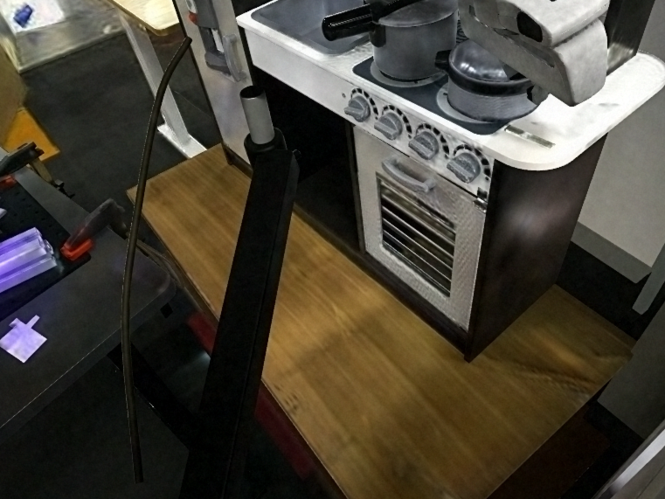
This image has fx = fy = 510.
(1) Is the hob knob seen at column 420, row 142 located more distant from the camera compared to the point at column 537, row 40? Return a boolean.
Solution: true
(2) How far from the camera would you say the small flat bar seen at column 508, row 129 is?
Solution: 24.4 in
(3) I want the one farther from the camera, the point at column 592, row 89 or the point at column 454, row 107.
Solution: the point at column 454, row 107
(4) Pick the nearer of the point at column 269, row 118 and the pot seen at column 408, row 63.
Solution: the point at column 269, row 118
